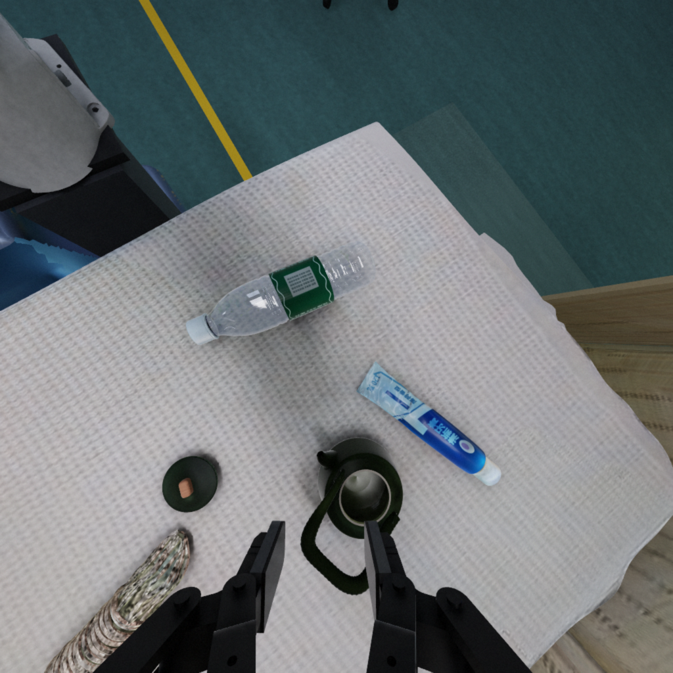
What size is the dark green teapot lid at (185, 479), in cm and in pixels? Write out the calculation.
Physical span ~ 6.1 cm
Edge pixels: (171, 465), (208, 502)
Span in pixels = sqrt((208 - 171)**2 + (502 - 465)**2) = 52 px
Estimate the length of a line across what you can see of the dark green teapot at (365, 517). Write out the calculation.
Physical span ~ 8.8 cm
Edge pixels: (316, 508), (397, 524)
Span in pixels = sqrt((397 - 316)**2 + (524 - 508)**2) = 83 px
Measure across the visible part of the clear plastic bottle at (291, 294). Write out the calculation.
Physical span ~ 6.0 cm
Edge pixels: (280, 268), (300, 316)
Span in pixels = sqrt((300 - 280)**2 + (316 - 268)**2) = 52 px
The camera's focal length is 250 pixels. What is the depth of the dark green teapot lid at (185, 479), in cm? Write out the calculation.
Depth = focal length * physical span / span in pixels = 250 * 6.1 / 52 = 29.3 cm
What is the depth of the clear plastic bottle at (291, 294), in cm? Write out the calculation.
Depth = focal length * physical span / span in pixels = 250 * 6.0 / 52 = 28.8 cm
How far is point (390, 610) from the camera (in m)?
0.09
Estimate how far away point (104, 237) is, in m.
0.42
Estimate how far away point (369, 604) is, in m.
0.30
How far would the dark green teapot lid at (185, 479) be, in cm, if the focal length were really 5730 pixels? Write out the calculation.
Depth = focal length * physical span / span in pixels = 5730 * 6.1 / 52 = 672.2 cm
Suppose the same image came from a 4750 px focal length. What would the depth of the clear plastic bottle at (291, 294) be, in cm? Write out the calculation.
Depth = focal length * physical span / span in pixels = 4750 * 6.0 / 52 = 548.1 cm
